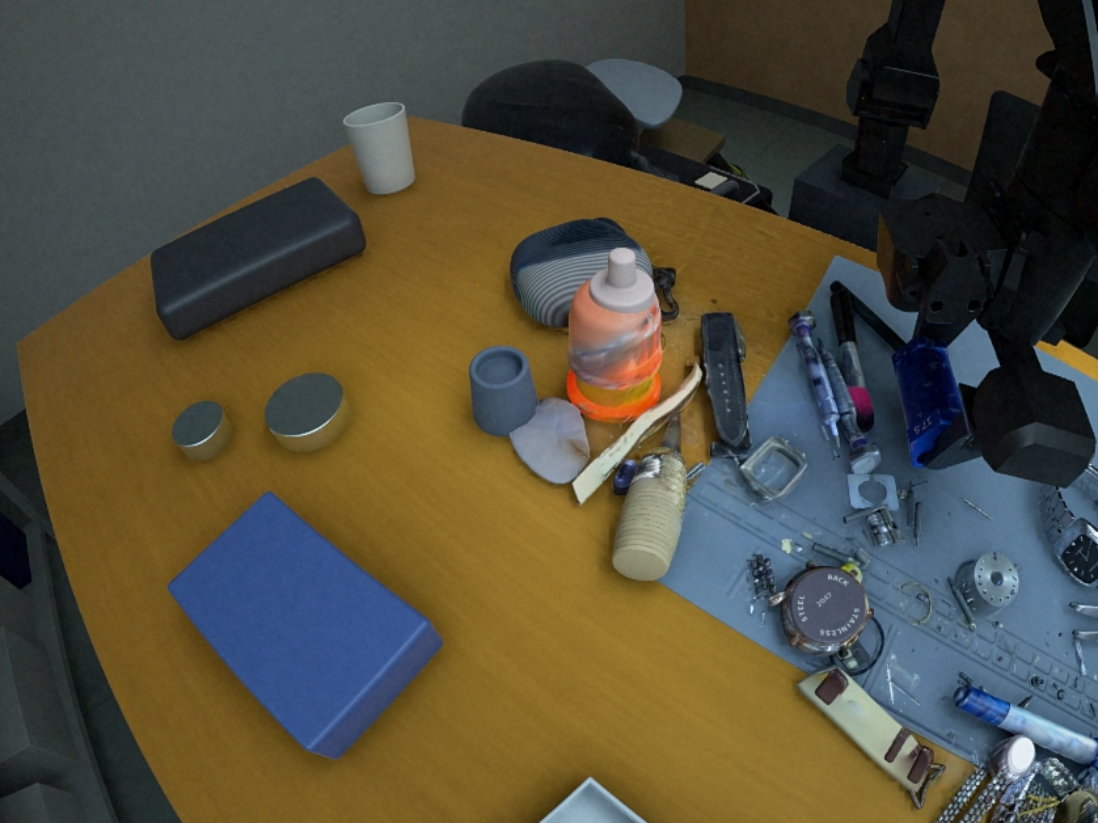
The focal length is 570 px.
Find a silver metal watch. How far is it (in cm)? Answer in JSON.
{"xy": [1077, 552], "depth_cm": 16.5}
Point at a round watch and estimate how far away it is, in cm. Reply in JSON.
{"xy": [841, 607], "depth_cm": 20.2}
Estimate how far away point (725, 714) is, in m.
0.193
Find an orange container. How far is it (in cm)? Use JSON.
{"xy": [602, 336], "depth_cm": 29.0}
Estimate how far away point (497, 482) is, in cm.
31.1
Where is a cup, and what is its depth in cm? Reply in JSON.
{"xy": [375, 131], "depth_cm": 54.7}
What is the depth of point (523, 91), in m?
1.006
